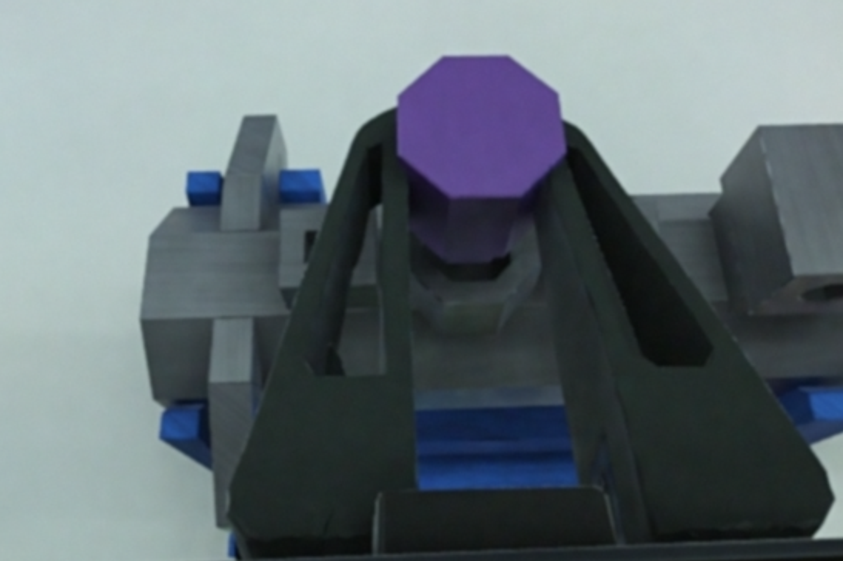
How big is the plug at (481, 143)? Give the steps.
Actual size ≈ 3.2 cm
Edges: (479, 55), (484, 261)
Size in the image = √((484 − 479)² + (261 − 55)²) = 206 px
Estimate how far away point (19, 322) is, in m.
0.273
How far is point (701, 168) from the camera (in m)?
0.304
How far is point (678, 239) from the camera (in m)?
0.158
